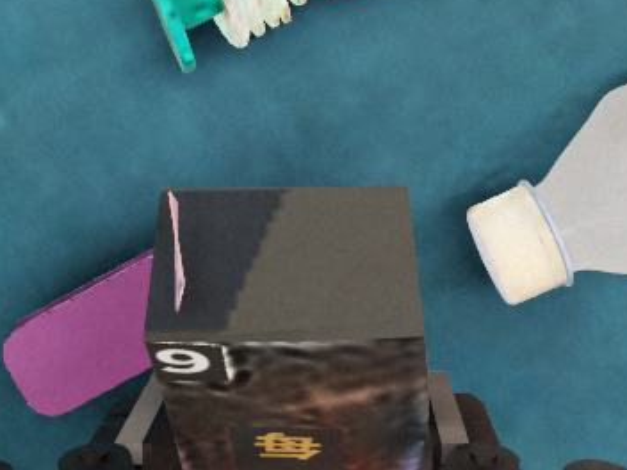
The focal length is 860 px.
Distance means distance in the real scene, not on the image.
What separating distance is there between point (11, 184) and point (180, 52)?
3.23 inches

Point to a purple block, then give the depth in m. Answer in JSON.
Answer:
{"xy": [61, 355], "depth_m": 0.258}

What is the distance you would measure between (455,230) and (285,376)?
151 mm

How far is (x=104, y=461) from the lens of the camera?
5.74 inches

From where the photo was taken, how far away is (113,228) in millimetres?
292

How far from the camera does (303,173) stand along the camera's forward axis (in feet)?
0.945

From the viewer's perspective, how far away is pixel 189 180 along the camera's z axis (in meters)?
0.290

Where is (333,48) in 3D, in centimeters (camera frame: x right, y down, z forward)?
(0.7, -6.2, 28.3)

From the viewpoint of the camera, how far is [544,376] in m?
0.293

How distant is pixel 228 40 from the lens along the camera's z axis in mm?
277

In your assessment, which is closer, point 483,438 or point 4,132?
point 483,438

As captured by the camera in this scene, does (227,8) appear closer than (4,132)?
Yes

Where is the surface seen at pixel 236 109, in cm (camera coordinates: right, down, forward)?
(-2.6, -4.2, 28.6)

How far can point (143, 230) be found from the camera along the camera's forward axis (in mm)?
292

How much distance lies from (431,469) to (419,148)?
5.91 inches

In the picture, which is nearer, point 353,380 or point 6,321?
point 353,380

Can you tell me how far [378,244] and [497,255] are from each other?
97 millimetres

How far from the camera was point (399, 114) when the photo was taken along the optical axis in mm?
285
